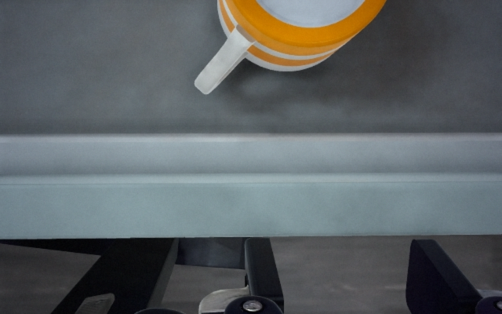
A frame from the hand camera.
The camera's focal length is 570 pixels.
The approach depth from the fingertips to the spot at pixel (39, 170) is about 4.3 cm.
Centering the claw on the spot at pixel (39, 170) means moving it 10.0 cm to the left and 1.7 cm up.
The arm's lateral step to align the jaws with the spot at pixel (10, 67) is 14.4 cm to the left.
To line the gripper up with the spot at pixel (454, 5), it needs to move 8.6 cm to the right.
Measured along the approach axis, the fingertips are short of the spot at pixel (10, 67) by 14.2 cm.
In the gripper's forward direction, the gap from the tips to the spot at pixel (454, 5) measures 15.0 cm.
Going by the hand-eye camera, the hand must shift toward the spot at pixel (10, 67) up.
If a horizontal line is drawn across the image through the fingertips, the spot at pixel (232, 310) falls below it.
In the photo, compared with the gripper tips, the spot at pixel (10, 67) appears higher.
